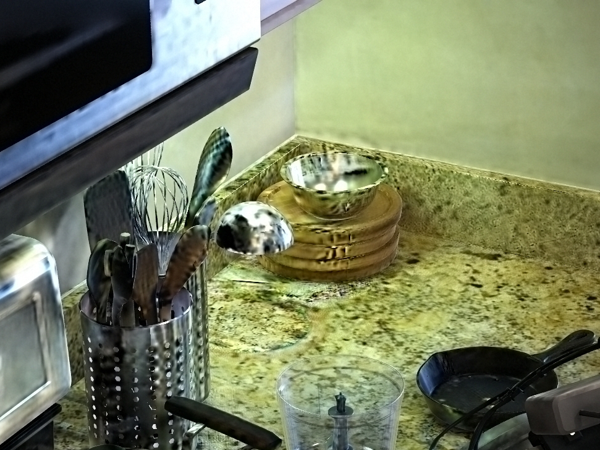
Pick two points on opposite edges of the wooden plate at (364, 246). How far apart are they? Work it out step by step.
Physical span ≈ 13.9 cm
Edges: (286, 255), (391, 238)
Apparent span = √((391 - 286)² + (255 - 238)²) = 106 px
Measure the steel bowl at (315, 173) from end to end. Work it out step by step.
Physical span ≈ 11.6 cm
Edges: (289, 185), (379, 185)
Apparent span = 379 - 289 = 90 px
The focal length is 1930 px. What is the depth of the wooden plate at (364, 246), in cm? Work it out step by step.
Distance from the camera = focal length × physical span / apparent span = 1930 × 13.9 / 106 = 253.1 cm
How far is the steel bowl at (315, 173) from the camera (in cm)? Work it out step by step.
Distance from the camera = focal length × physical span / apparent span = 1930 × 11.6 / 90 = 248.8 cm
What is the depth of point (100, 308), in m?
2.043
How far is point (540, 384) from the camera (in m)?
2.203
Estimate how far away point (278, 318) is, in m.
2.401
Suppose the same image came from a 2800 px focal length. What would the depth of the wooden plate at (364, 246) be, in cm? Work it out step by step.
Distance from the camera = focal length × physical span / apparent span = 2800 × 13.9 / 106 = 367.2 cm
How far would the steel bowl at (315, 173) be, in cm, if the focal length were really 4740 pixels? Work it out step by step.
Distance from the camera = focal length × physical span / apparent span = 4740 × 11.6 / 90 = 610.9 cm
